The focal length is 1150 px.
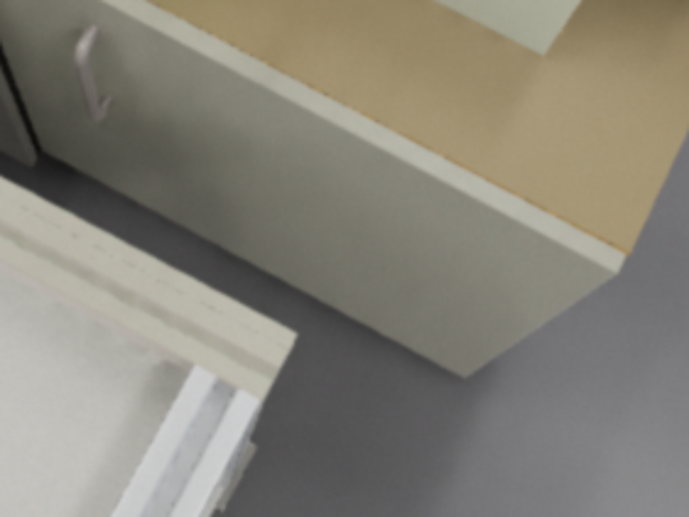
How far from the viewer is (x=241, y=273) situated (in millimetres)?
1101

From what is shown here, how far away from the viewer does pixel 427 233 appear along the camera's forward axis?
774mm

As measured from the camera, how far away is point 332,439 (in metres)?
1.07

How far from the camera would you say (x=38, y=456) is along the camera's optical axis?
591 millimetres

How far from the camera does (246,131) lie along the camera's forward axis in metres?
0.77

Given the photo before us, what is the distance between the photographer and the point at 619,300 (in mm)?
1139

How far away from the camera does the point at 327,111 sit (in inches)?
26.98

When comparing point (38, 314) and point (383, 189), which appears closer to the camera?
point (38, 314)

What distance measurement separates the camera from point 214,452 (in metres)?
0.56

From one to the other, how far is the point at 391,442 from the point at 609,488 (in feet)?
0.68

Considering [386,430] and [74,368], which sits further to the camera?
[386,430]

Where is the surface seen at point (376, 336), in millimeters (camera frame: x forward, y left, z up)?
(1101, -30, -75)

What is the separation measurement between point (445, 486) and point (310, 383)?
0.16 meters

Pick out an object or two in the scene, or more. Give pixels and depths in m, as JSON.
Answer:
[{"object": "cupboard", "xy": [371, 221], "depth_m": 0.807}]

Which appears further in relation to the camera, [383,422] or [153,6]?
[383,422]

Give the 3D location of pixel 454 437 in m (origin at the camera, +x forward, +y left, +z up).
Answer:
(1.086, -0.102, -0.167)

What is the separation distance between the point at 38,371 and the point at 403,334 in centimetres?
48.4

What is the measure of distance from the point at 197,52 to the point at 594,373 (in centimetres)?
58.8
